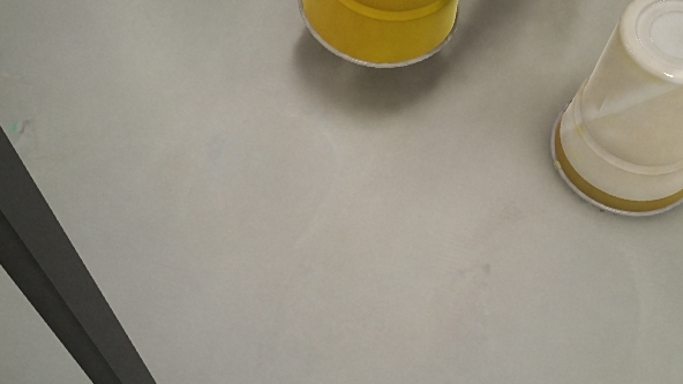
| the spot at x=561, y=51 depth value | 0.452 m |
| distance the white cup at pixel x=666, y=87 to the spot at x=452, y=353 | 0.134 m |
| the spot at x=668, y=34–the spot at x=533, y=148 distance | 0.089 m |
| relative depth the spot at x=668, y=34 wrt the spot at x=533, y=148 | -0.068 m |
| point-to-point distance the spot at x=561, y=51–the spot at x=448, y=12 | 0.088 m |
